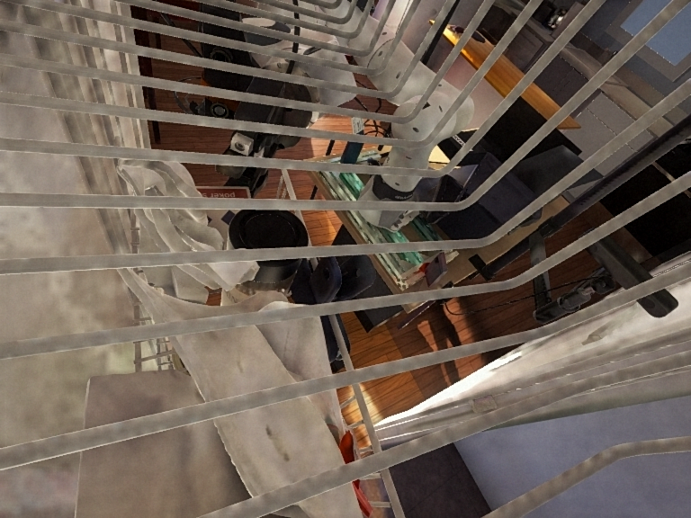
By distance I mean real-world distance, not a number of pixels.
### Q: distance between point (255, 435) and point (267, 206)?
72 mm

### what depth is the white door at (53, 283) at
114 mm

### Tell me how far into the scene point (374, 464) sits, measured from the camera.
49 mm

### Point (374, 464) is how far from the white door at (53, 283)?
127 mm

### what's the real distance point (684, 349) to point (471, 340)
1487 mm

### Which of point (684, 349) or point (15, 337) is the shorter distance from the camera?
Point (15, 337)

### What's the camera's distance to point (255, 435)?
99 mm

